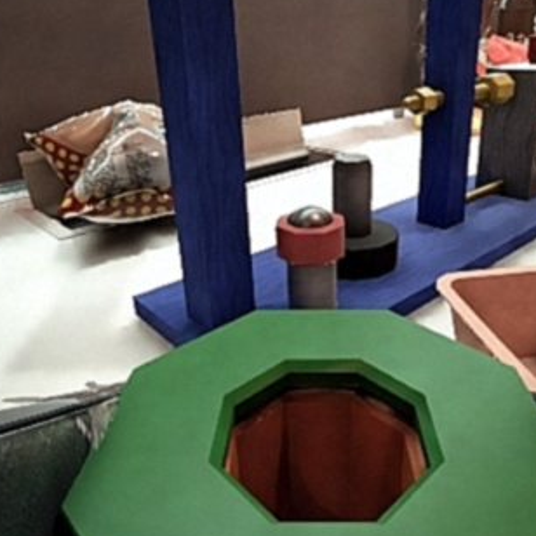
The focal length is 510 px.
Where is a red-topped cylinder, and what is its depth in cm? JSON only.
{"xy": [296, 244], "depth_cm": 23.3}
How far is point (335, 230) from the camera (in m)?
0.236
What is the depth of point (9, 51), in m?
0.484
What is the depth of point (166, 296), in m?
0.289
